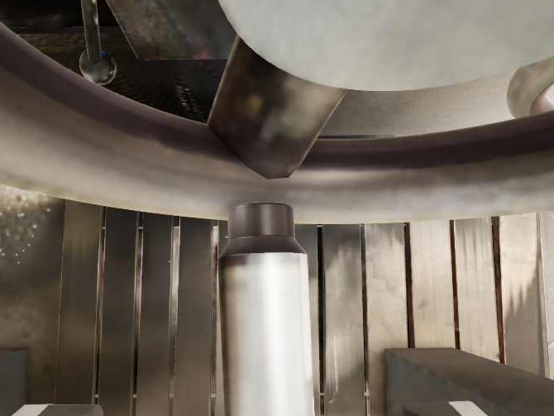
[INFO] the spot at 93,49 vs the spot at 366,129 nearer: The spot at 93,49.
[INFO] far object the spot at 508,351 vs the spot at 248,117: The spot at 508,351.
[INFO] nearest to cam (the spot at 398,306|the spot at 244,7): The spot at 244,7.
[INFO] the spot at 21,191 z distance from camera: 906 millimetres.
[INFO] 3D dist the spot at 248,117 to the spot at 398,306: 849 millimetres.
